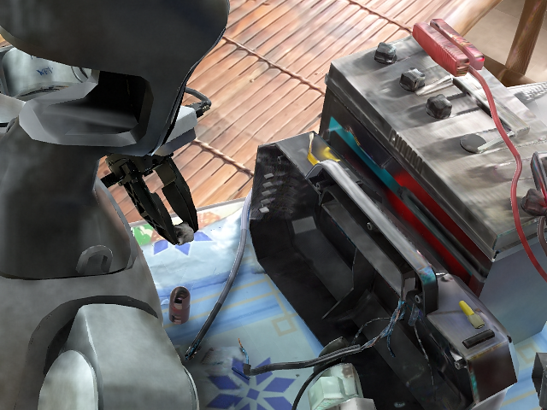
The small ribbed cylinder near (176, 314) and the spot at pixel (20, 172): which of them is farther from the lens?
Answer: The small ribbed cylinder near (176, 314)
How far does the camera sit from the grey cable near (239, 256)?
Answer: About 1072 mm
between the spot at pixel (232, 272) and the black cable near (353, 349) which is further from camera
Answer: The spot at pixel (232, 272)
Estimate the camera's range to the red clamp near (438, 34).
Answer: About 962 mm
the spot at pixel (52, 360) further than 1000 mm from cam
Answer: No
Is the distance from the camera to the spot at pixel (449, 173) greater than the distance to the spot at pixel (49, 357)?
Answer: Yes
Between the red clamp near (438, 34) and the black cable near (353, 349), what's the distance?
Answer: About 304 mm
